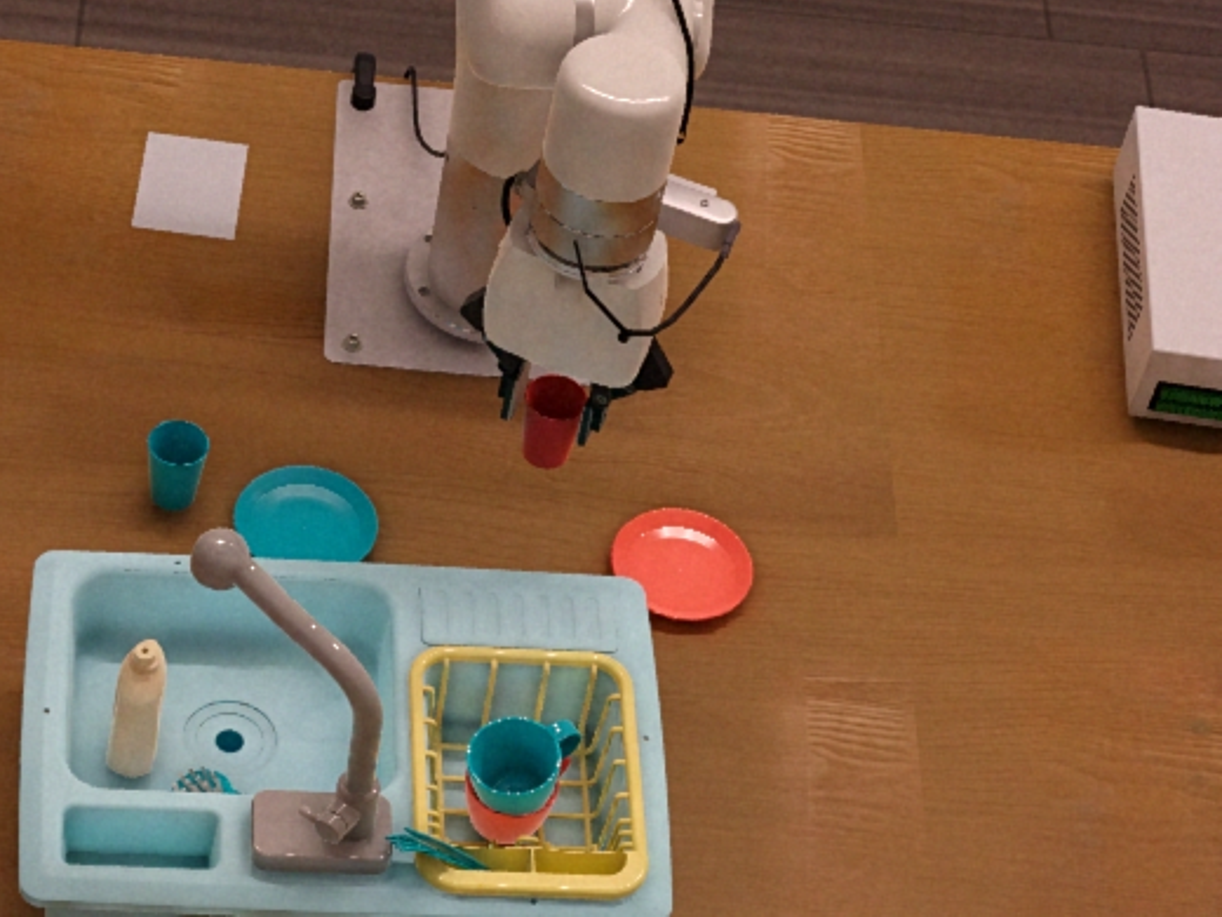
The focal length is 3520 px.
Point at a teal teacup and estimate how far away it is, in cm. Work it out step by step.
Pixel: (522, 781)
Opposite edges: (488, 807), (536, 722)
Size in the image = sqrt((536 - 488)**2 + (807 - 722)**2) = 98 px
Physical size ~ 6.2 cm
Distance from the camera = focal length * physical size / size in the image = 3520 * 6.2 / 98 = 222.7 cm
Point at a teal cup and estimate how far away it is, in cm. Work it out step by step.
Pixel: (165, 469)
Opposite edges: (178, 421), (178, 510)
Size in the image = 510 - 421 = 89 px
Physical size ~ 6.1 cm
Distance from the camera = focal length * physical size / size in the image = 3520 * 6.1 / 89 = 241.3 cm
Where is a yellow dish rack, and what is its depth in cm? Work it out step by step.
Pixel: (581, 868)
Opposite edges: (411, 773), (641, 773)
Size in the image = 641 - 411 = 230 px
Physical size ~ 14.4 cm
Distance from the camera = focal length * physical size / size in the image = 3520 * 14.4 / 230 = 220.4 cm
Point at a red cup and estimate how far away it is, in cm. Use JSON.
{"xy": [544, 417], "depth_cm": 228.1}
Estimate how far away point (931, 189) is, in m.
2.73
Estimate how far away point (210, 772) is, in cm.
219.0
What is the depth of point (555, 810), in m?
2.24
